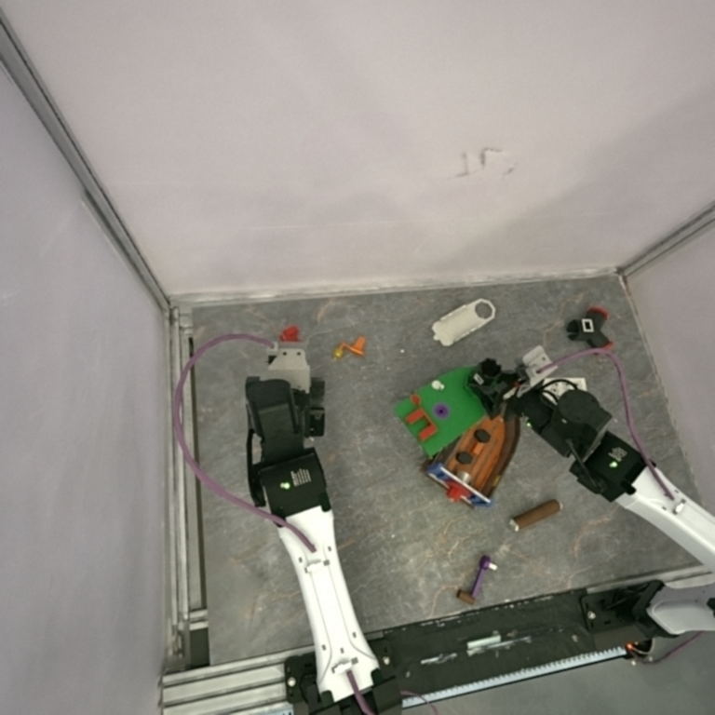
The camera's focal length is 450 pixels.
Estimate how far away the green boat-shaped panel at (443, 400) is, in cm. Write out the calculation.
Physical size ≈ 11.2 cm
Edge pixels: (431, 382), (465, 431)
Size in pixels = √((465 − 431)² + (431 − 382)²) = 60 px
Depth = focal length × physical size / size in pixels = 450 × 11.2 / 60 = 84.0 cm
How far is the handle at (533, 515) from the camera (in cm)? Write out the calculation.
Physical size ≈ 11.9 cm
Edge pixels: (512, 526), (560, 502)
Size in pixels = √((560 − 512)² + (526 − 502)²) = 54 px
Depth = focal length × physical size / size in pixels = 450 × 11.9 / 54 = 99.2 cm
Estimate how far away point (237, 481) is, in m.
0.912
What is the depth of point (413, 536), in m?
0.931
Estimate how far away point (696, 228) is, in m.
1.023
